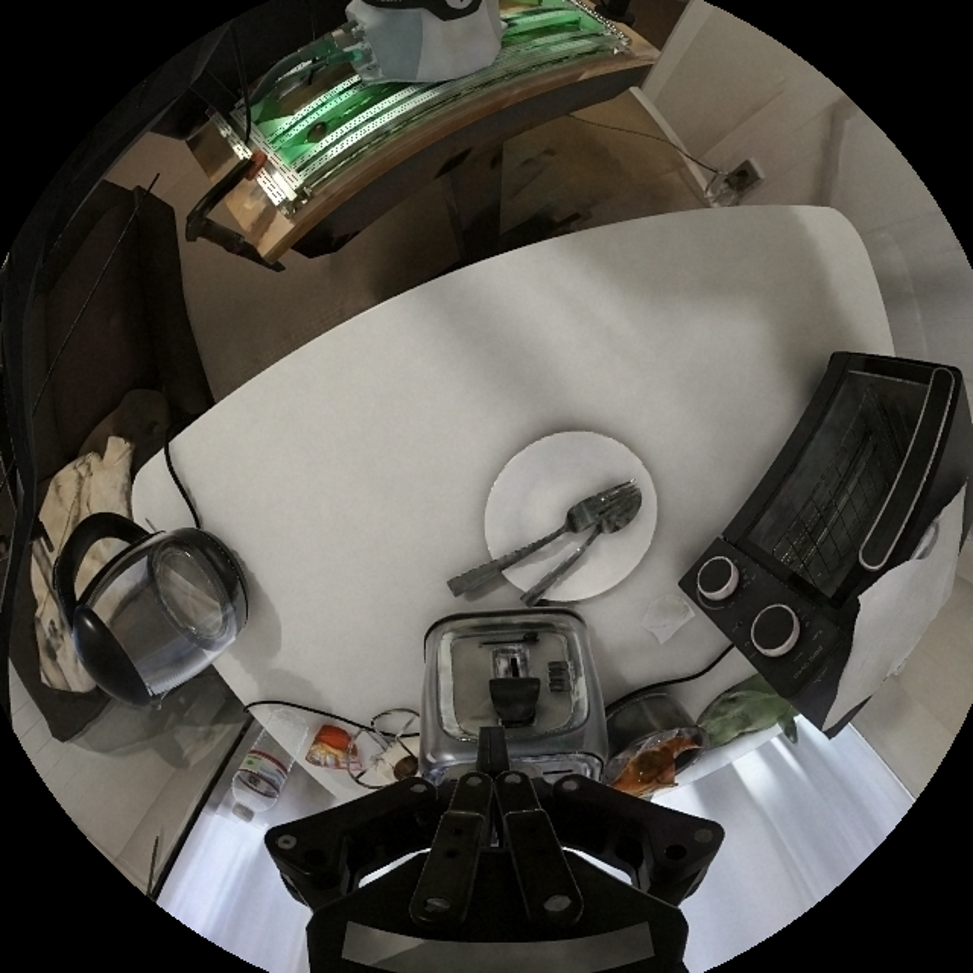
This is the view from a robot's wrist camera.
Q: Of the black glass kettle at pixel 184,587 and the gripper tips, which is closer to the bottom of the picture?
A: the gripper tips
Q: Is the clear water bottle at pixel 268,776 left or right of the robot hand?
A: left
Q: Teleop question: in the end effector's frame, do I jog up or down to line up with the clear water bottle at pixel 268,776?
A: down
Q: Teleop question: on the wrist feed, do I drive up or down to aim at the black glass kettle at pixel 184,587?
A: up
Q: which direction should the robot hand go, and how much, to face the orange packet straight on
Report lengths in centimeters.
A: right by 19.1 cm; down by 16.6 cm
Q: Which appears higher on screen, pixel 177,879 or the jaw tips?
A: the jaw tips
